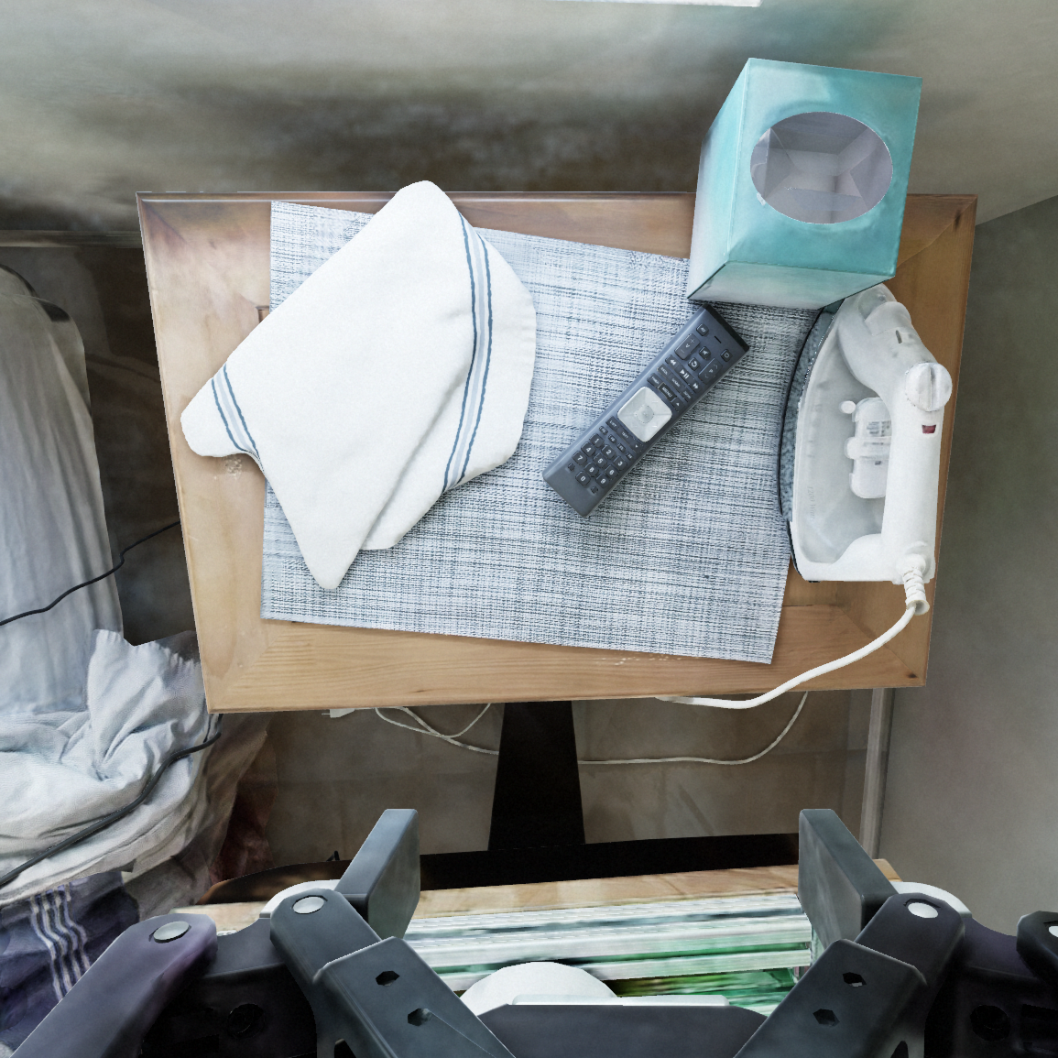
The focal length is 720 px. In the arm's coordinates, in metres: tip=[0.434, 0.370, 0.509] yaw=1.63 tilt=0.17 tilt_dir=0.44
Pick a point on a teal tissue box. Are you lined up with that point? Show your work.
Teal tissue box: at (801, 197)
Going straight down, the gripper lands at: (559, 513)
Offset right in the image: about 0.143 m
Offset up in the image: about 0.217 m
Image right, in the arm's axes = (cos(yaw), sin(yaw)) = (cos(1.63), sin(1.63)) = (-0.059, 0.998)
Image up, in the arm's axes = (-sin(yaw), cos(yaw)) = (-0.998, -0.059)
Move = offset right * image right + offset up * image up = 0.143 * (-0.059, 0.998) + 0.217 * (-0.998, -0.059) = (-0.225, 0.130) m
Goal = tip + move = (0.434, 0.370) + (-0.225, 0.130) = (0.209, 0.500) m
Length of the move = sqrt((-0.225)^2 + 0.130^2) = 0.260 m
Lined up (within 0.02 m)? 0.260 >= 0.02, so no
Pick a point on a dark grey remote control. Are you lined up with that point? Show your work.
Dark grey remote control: at (633, 430)
Going straight down, the gripper lands at: (559, 513)
Offset right in the image: about 0.057 m
Offset up in the image: about 0.071 m
Image right, in the arm's axes = (cos(yaw), sin(yaw)) = (cos(1.63), sin(1.63)) = (-0.059, 0.998)
Image up, in the arm's axes = (-sin(yaw), cos(yaw)) = (-0.998, -0.059)
Move = offset right * image right + offset up * image up = 0.057 * (-0.059, 0.998) + 0.071 * (-0.998, -0.059) = (-0.074, 0.053) m
Goal = tip + move = (0.434, 0.370) + (-0.074, 0.053) = (0.360, 0.423) m
Length of the move = sqrt((-0.074)^2 + 0.053^2) = 0.091 m
Lined up (within 0.02 m)? 0.091 >= 0.02, so no
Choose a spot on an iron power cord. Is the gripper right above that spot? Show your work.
Iron power cord: at (815, 670)
Going straight down, the gripper lands at: (559, 513)
Offset right in the image: about 0.181 m
Offset up in the image: about -0.094 m
Image right, in the arm's axes = (cos(yaw), sin(yaw)) = (cos(1.63), sin(1.63)) = (-0.059, 0.998)
Image up, in the arm's axes = (-sin(yaw), cos(yaw)) = (-0.998, -0.059)
Move = offset right * image right + offset up * image up = 0.181 * (-0.059, 0.998) + (-0.094) * (-0.998, -0.059) = (0.083, 0.186) m
Goal = tip + move = (0.434, 0.370) + (0.083, 0.186) = (0.517, 0.556) m
Length of the move = sqrt(0.083^2 + 0.186^2) = 0.204 m
Lined up (within 0.02 m)? 0.204 >= 0.02, so no
